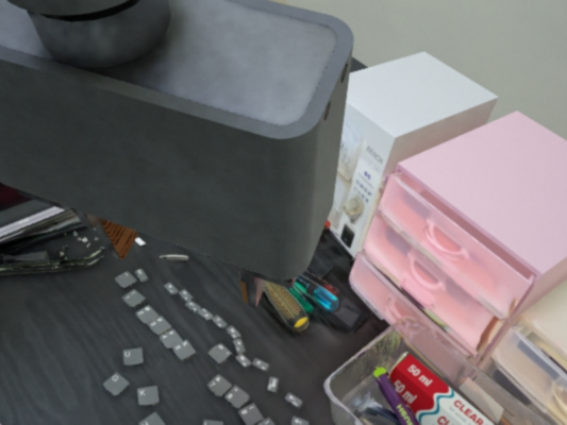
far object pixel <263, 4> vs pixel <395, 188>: pixel <395, 188>
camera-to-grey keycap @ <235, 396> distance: 45 centimeters
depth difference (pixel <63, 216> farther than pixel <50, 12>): 41 centimeters
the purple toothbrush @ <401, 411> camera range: 45 centimeters
